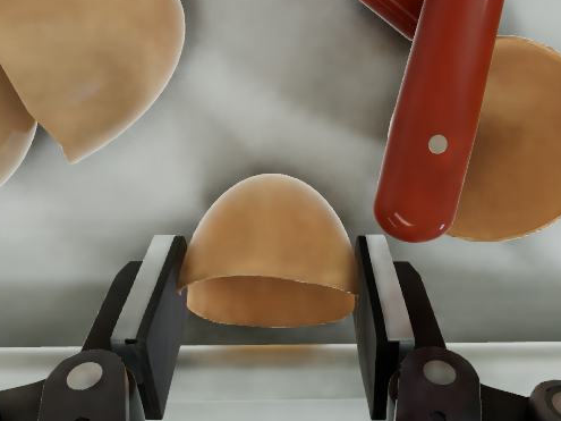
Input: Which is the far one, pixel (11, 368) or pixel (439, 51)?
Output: pixel (11, 368)
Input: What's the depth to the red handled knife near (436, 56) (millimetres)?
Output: 93 millimeters
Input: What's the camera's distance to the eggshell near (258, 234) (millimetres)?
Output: 100 millimeters
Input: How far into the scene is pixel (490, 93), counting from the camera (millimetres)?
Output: 124 millimeters
